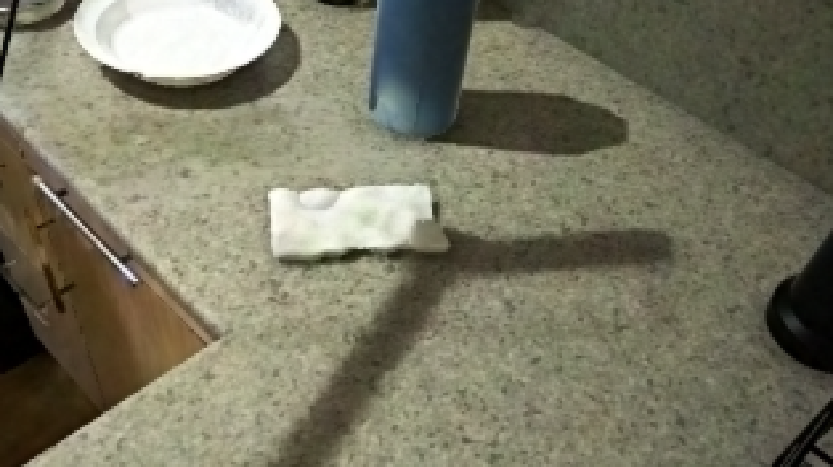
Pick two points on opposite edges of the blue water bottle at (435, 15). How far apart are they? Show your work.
Actual span ≈ 9.9 cm
Edge pixels: (376, 5), (474, 22)
Apparent span = √((474 − 376)² + (22 − 5)²) = 99 px
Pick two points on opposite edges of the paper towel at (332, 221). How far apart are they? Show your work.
Actual span ≈ 15.7 cm
Edge pixels: (271, 225), (432, 215)
Apparent span = √((432 − 271)² + (225 − 215)²) = 161 px
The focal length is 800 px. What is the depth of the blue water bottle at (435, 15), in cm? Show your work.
Depth = focal length × actual span / apparent span = 800 × 9.9 / 99 = 80.0 cm
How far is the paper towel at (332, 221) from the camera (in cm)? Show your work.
Depth = focal length × actual span / apparent span = 800 × 15.7 / 161 = 78.0 cm
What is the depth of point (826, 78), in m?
0.83
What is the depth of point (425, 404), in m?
0.66
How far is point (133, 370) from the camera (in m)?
1.17
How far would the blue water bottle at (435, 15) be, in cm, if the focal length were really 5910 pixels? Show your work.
Depth = focal length × actual span / apparent span = 5910 × 9.9 / 99 = 591.0 cm
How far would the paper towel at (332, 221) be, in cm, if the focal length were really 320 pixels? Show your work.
Depth = focal length × actual span / apparent span = 320 × 15.7 / 161 = 31.2 cm
